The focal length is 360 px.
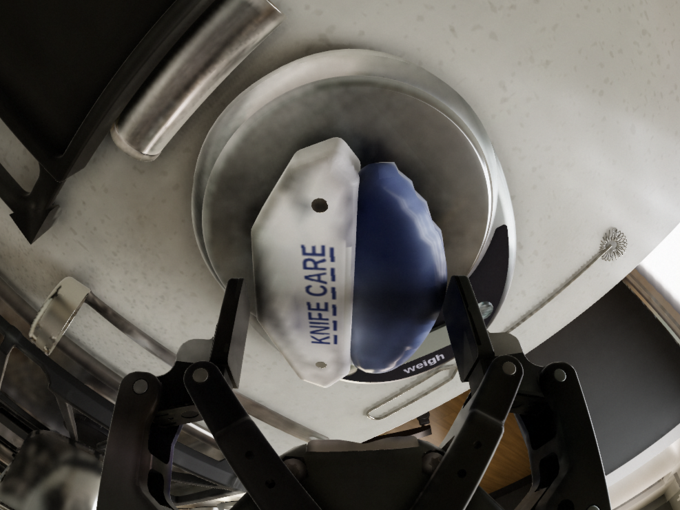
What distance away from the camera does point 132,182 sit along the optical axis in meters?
0.17

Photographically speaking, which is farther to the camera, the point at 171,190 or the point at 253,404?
the point at 253,404

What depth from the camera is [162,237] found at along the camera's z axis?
0.619 ft

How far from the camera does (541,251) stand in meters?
0.20

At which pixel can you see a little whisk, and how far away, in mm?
[530, 315], 232 mm

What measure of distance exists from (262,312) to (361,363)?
0.05 metres

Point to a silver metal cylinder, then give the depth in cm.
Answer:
[238,36], 11.4 cm

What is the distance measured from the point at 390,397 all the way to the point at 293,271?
0.636 feet

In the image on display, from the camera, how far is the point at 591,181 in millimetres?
180

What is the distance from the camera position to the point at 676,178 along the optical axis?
0.18m

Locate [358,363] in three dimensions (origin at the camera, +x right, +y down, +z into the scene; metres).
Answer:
(0.009, 0.051, 0.163)

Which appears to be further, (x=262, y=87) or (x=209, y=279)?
(x=209, y=279)

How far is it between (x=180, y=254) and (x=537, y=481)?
8.10 inches

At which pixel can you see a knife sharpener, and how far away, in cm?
[350, 286], 13.1 cm

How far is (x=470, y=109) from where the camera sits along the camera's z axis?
0.14 meters

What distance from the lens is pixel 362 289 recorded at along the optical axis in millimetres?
133

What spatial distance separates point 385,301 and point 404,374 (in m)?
0.11

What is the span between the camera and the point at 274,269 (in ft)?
0.42

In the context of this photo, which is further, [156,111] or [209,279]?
[209,279]

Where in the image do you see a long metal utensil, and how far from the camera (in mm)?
(45, 331), 157 mm

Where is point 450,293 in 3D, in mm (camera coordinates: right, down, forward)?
(44, 16, 138)
